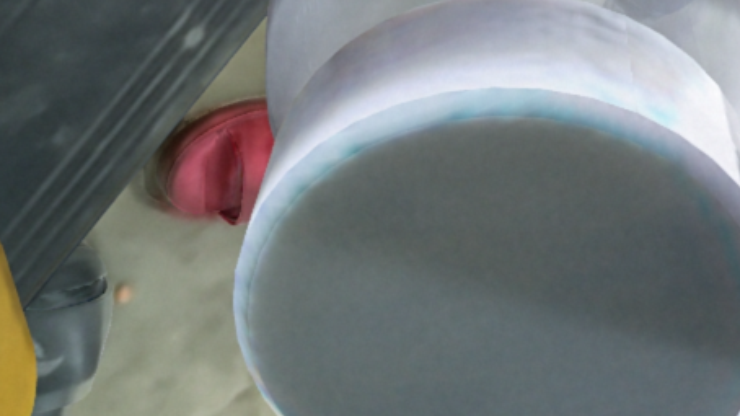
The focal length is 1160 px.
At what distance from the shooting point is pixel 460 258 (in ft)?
0.235

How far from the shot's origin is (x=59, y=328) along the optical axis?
1017mm

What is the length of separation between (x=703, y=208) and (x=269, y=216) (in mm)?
26

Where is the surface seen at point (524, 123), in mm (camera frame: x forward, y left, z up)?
(66, -9, 5)

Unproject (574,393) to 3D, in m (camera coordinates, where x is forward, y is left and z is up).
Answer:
(0.077, -0.014, -0.012)

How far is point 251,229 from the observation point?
0.241 feet

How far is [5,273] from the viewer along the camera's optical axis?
0.079 m

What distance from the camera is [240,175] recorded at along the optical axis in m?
1.086

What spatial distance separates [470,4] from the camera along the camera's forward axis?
0.248 feet

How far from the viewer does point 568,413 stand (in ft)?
0.255

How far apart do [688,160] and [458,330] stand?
0.061 ft

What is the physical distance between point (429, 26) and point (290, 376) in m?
0.025

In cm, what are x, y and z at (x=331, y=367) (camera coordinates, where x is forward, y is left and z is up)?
(7.8, 0.2, -1.1)

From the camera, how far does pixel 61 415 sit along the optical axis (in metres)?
1.135

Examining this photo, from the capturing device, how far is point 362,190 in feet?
0.228
